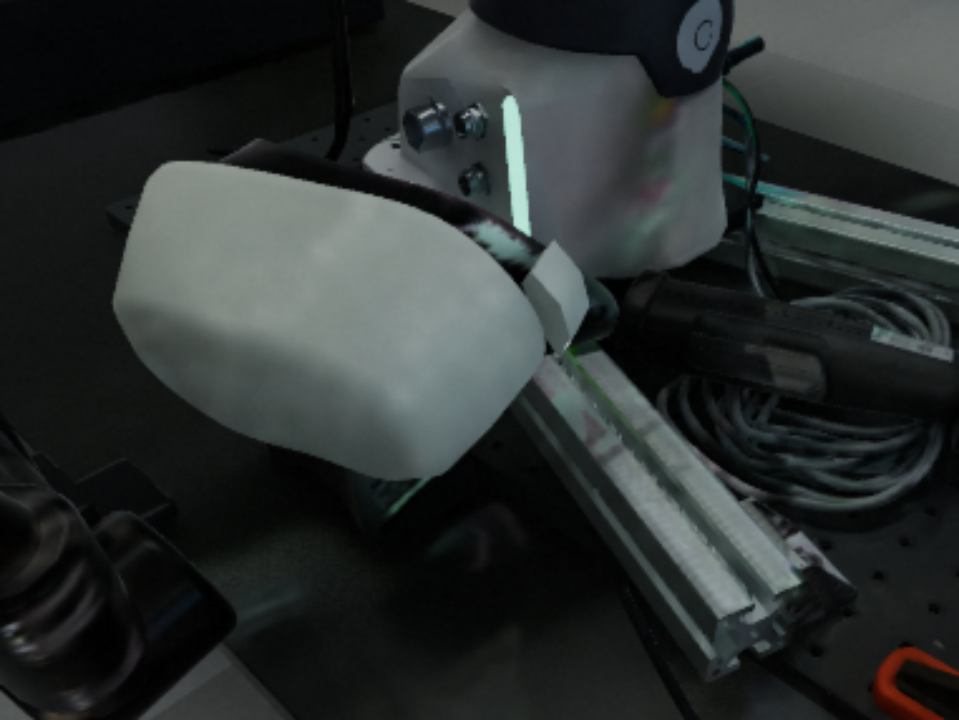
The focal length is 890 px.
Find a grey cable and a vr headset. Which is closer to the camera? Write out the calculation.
Grey cable: pixel (748, 431), depth ≈ 40.7 cm
Vr headset: pixel (295, 263), depth ≈ 28.7 cm
Compare the depths: 28.7 < 40.7
Closer: vr headset
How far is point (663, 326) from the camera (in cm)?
42.8
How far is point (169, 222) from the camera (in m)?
0.31
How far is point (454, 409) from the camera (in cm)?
29.3
